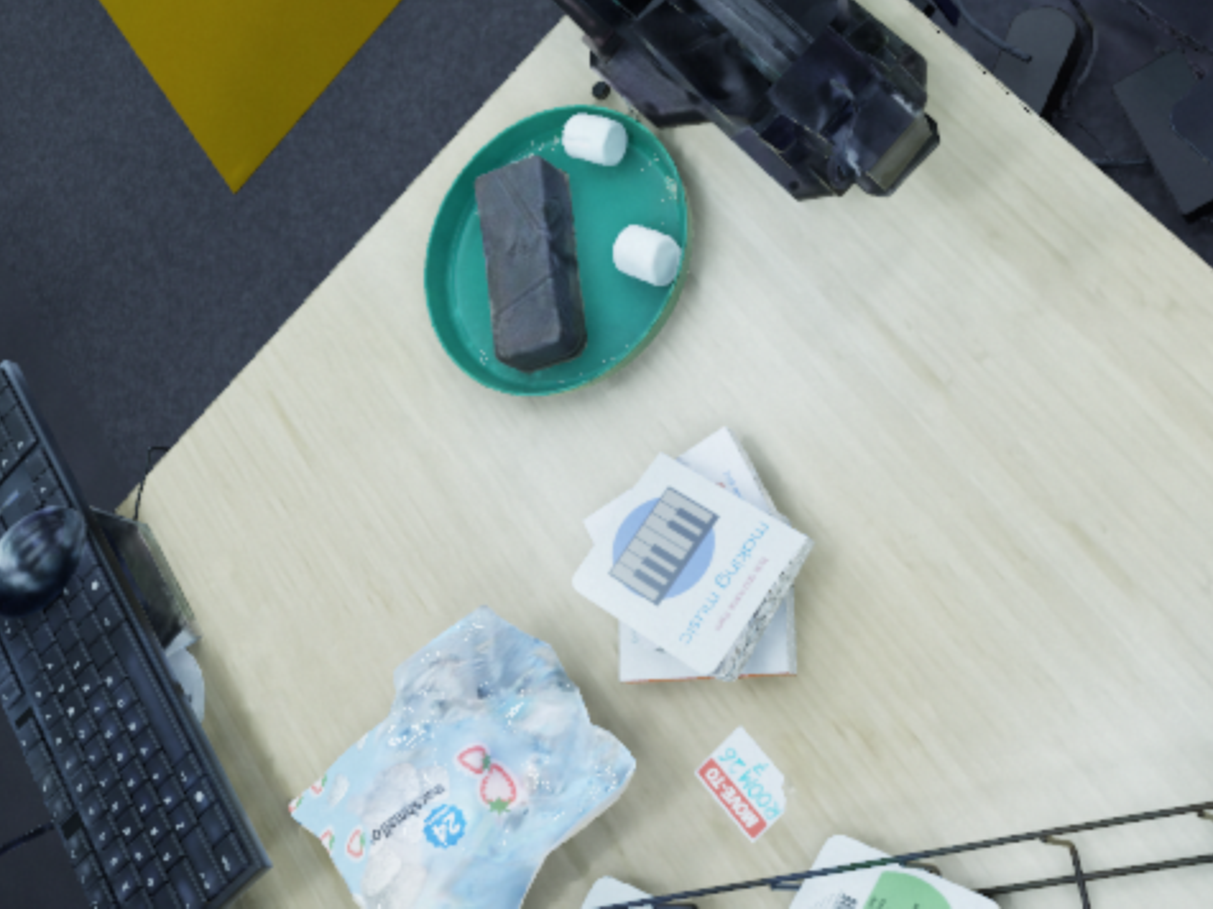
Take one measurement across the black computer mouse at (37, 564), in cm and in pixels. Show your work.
Physical size ≈ 5.5 cm
Edges: (5, 532), (62, 589)
Size in pixels = √((62 − 5)² + (589 − 532)²) = 81 px
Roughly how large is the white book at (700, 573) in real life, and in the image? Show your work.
Physical size ≈ 10.3 cm
Edges: (610, 521), (773, 616)
Size in pixels = √((773 − 610)² + (616 − 521)²) = 189 px
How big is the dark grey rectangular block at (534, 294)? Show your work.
Physical size ≈ 13.0 cm
Edges: (519, 161), (543, 370)
Size in pixels = √((543 − 519)² + (370 − 161)²) = 210 px
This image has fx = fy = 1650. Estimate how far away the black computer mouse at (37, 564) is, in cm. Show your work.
Distance = focal length × physical size ÷ size in pixels = 1650 × 5.5 ÷ 81 = 112.0 cm
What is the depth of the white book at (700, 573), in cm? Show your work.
Distance = focal length × physical size ÷ size in pixels = 1650 × 10.3 ÷ 189 = 89.9 cm
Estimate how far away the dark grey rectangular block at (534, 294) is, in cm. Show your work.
Distance = focal length × physical size ÷ size in pixels = 1650 × 13.0 ÷ 210 = 102.1 cm
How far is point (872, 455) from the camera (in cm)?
88.7
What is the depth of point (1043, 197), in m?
0.86
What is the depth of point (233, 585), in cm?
112.2
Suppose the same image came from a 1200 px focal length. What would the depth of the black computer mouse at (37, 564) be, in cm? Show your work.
Distance = focal length × physical size ÷ size in pixels = 1200 × 5.5 ÷ 81 = 81.5 cm
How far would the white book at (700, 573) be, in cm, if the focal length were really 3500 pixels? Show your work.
Distance = focal length × physical size ÷ size in pixels = 3500 × 10.3 ÷ 189 = 190.7 cm
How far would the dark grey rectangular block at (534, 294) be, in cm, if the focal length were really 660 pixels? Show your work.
Distance = focal length × physical size ÷ size in pixels = 660 × 13.0 ÷ 210 = 40.9 cm
